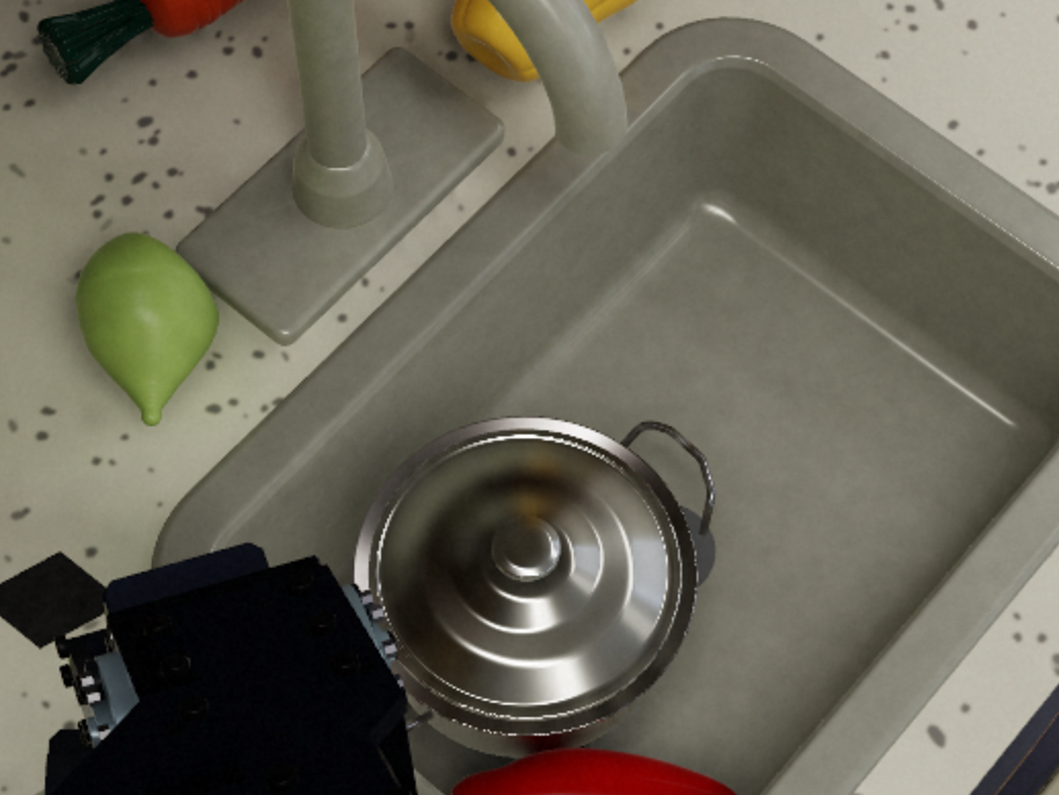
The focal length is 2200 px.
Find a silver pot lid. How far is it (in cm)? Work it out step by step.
Position in the image: (529, 566)
Edges: (368, 574), (682, 574)
Span in pixels = 682 − 368 = 314 px
Real span ≈ 8.9 cm
Distance from the camera = focal length × real span ÷ span in pixels = 2200 × 8.9 ÷ 314 = 62.4 cm
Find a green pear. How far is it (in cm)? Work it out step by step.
Position in the image: (132, 296)
Edges: (96, 252), (190, 373)
Span in pixels = √((190 − 96)² + (373 − 252)²) = 153 px
Real span ≈ 4.4 cm
Distance from the camera = focal length × real span ÷ span in pixels = 2200 × 4.4 ÷ 153 = 63.3 cm
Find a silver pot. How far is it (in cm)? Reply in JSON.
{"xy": [549, 732], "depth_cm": 60.4}
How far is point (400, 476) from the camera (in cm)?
63.6
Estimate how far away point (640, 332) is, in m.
0.71
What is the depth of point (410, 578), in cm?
61.8
